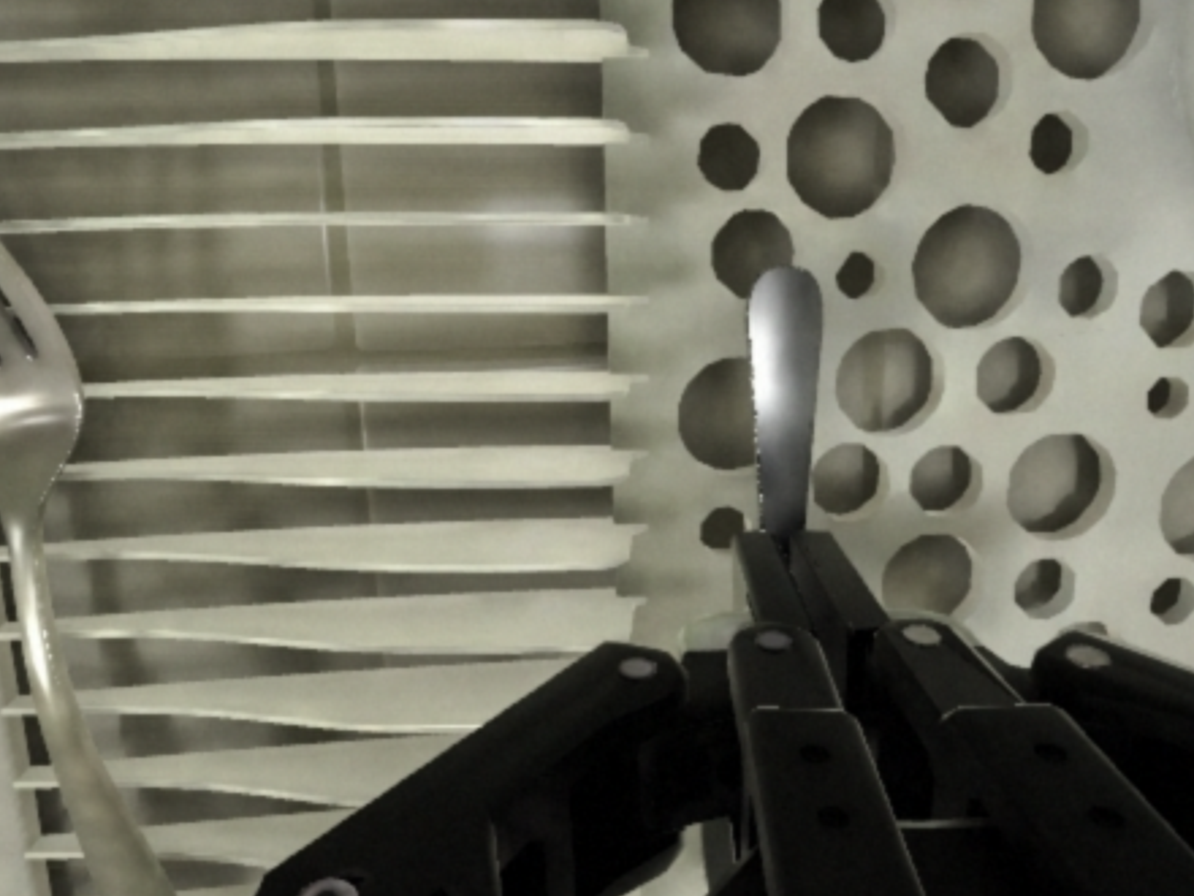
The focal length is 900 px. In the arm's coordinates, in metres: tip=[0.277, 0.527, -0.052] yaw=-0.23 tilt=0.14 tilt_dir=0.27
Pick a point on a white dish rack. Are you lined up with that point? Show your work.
White dish rack: at (1192, 39)
Where the gripper would land: (727, 518)
Gap right in the picture ≈ 0.082 m
Gap up in the picture ≈ 0.094 m
Picture right, in the arm's axes = (cos(yaw), sin(yaw)) = (cos(-0.23), sin(-0.23)) = (0.974, -0.228)
Picture up, in the arm's axes = (-sin(yaw), cos(yaw)) = (0.228, 0.974)
Move = gap right × picture right + gap up × picture up = 0.082 × (0.974, -0.228) + 0.094 × (0.228, 0.974) = (0.101, 0.073) m
Goal = tip + move = (0.277, 0.527) + (0.101, 0.073) = (0.378, 0.600) m
Length of the move = √(0.101² + 0.073²) = 0.125 m
Lined up (within 0.02 m)? 0.125 ≥ 0.02, so no
